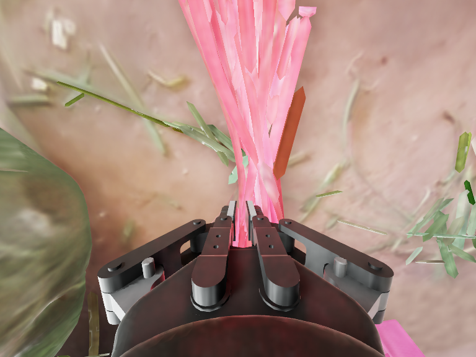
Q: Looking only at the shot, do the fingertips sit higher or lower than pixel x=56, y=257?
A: Higher
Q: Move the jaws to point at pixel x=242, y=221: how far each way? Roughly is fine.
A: Right: 0 cm, then down: 2 cm
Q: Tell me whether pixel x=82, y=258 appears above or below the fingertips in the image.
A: Below
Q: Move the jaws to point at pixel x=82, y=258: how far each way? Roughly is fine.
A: Left: 20 cm, then down: 8 cm
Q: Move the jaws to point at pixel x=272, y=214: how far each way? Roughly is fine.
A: Right: 4 cm, then down: 1 cm
